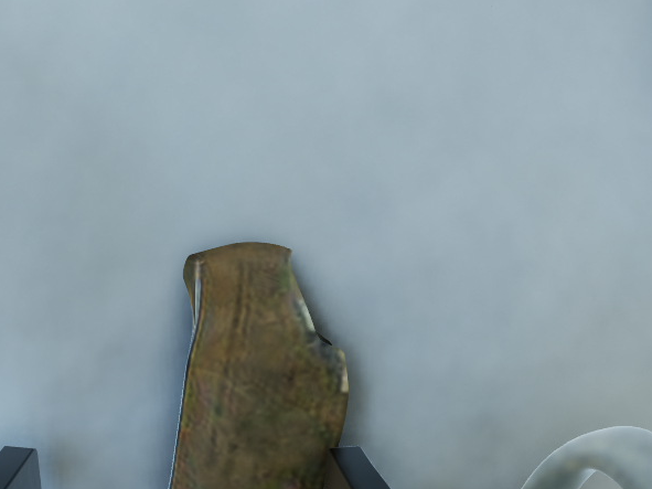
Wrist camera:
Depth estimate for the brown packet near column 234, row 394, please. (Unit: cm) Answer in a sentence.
The camera is separated from the brown packet near column 234, row 394 by 10.6 centimetres.
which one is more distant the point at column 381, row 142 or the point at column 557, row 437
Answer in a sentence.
Comparing the point at column 557, row 437 and the point at column 381, row 142, the more distant object is the point at column 557, row 437.
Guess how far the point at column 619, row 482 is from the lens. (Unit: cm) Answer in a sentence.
From the viewpoint of this photo, the point at column 619, row 482 is 9.2 centimetres away.
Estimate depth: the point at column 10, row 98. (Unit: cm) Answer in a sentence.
As far as I can tell, the point at column 10, row 98 is 10.2 centimetres from the camera.
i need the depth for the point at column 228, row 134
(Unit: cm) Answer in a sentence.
The estimated depth of the point at column 228, row 134 from the camera is 11.7 centimetres.
